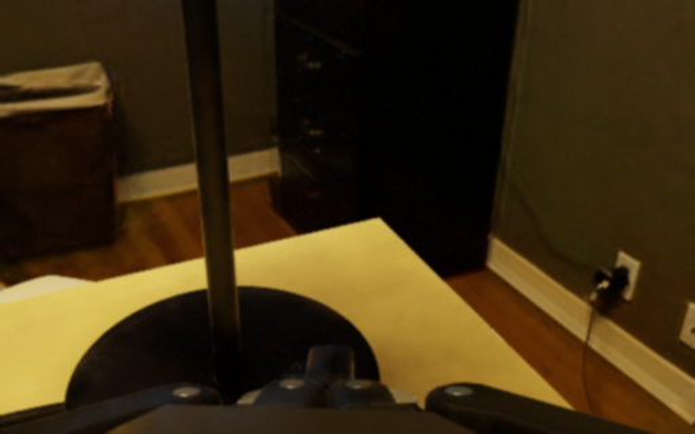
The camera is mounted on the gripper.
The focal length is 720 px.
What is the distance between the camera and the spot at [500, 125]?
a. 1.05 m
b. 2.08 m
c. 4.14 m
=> b
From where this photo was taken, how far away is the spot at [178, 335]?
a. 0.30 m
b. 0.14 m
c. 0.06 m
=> a
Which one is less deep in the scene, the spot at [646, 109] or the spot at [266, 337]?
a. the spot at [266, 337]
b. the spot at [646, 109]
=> a
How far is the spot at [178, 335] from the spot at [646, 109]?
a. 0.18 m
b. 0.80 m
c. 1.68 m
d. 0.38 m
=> c
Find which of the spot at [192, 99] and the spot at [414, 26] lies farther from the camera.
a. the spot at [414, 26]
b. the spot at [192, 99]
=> a
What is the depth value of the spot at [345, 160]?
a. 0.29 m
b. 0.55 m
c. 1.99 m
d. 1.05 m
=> c
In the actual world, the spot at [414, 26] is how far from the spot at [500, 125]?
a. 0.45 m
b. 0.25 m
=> a
